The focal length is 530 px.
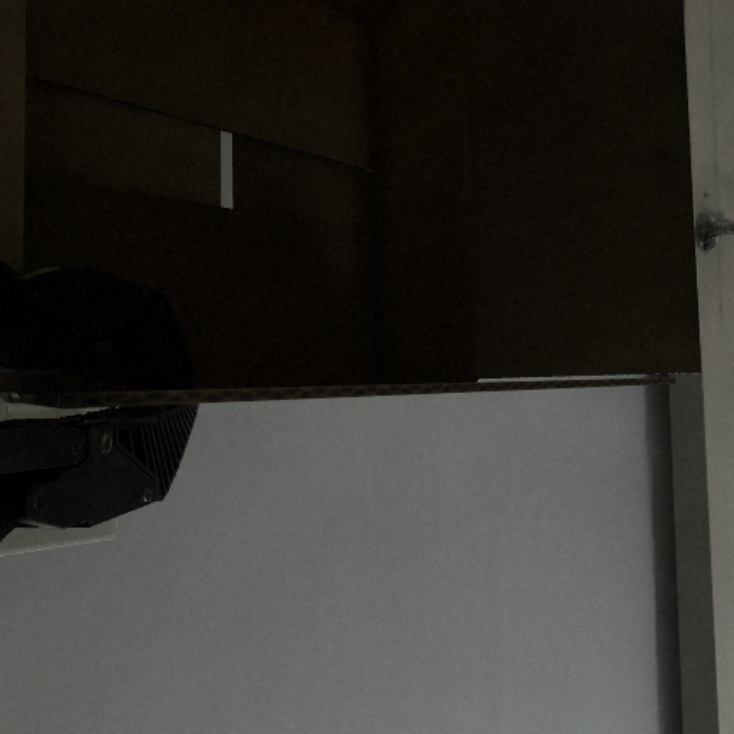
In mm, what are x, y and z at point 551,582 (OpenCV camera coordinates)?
(213, 250, 617)

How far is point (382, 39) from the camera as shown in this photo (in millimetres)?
340

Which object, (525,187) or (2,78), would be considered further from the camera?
(525,187)

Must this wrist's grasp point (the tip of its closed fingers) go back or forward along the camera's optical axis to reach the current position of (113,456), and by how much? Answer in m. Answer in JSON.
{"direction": "back", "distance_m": 0.067}

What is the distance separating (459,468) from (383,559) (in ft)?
0.402

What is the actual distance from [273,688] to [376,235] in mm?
364

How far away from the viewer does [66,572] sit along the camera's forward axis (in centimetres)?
35.5

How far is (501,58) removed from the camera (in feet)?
0.882

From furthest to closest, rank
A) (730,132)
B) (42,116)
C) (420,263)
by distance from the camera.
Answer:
(730,132), (420,263), (42,116)

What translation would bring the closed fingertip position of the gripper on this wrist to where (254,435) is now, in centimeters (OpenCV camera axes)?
(-2.0, 4.5, 22.7)

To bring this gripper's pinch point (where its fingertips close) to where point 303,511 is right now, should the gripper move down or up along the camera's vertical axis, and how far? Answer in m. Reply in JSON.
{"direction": "down", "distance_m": 0.112}

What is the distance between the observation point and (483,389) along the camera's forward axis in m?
0.133

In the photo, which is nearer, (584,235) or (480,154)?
(584,235)

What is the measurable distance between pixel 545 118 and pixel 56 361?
0.785ft

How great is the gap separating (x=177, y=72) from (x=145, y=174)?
5.7cm

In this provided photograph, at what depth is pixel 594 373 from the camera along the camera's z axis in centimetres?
24.1

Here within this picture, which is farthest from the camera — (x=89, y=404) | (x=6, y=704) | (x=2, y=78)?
(x=6, y=704)

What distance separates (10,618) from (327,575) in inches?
9.01

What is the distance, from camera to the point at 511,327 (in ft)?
0.861

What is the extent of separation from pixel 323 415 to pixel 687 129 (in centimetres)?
32.9

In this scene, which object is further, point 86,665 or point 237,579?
point 237,579

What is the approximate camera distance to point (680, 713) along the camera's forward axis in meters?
0.752

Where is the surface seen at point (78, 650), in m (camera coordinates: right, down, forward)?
(-0.193, 0.190, 0.357)

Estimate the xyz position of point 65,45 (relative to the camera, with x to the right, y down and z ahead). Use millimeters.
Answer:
(-137, -146, 242)

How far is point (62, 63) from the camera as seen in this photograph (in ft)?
0.790

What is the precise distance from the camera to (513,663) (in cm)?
57.8

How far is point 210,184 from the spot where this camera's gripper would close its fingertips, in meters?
0.132
